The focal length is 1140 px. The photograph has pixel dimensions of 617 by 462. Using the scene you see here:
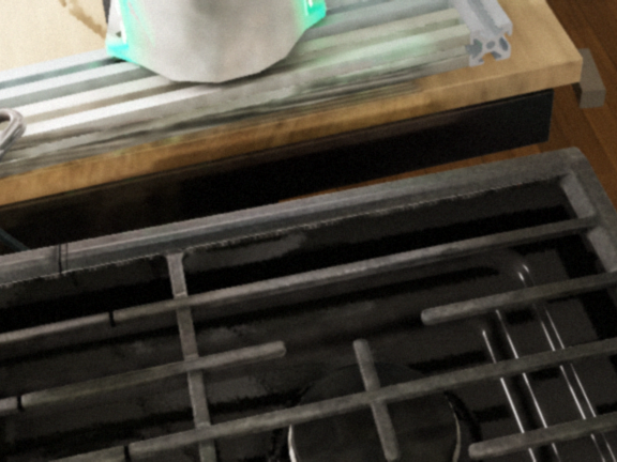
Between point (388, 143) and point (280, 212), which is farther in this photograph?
point (388, 143)

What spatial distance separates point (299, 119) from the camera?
94.9 cm

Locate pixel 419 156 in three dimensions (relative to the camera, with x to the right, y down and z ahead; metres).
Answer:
(0.098, -0.066, 1.009)

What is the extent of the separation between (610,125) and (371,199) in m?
1.523

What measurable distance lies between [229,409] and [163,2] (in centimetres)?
32.8

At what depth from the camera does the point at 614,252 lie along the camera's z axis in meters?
0.745

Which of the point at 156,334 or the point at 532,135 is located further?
the point at 532,135

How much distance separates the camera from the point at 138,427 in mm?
751

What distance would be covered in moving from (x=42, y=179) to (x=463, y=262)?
0.353m

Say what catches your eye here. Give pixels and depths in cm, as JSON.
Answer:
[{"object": "stovetop", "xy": [180, 245], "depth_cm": 77.2}]

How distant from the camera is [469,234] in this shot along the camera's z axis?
815 millimetres

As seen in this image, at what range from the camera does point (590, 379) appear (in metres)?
0.723

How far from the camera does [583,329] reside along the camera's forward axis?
0.751 meters

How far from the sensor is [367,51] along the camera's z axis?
37.05 inches

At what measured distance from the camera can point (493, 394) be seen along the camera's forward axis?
75.2 cm

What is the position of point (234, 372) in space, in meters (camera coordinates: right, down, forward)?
(-0.050, 0.096, 0.776)

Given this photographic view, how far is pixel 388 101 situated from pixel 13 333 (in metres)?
0.383

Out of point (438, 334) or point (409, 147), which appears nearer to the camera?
point (438, 334)
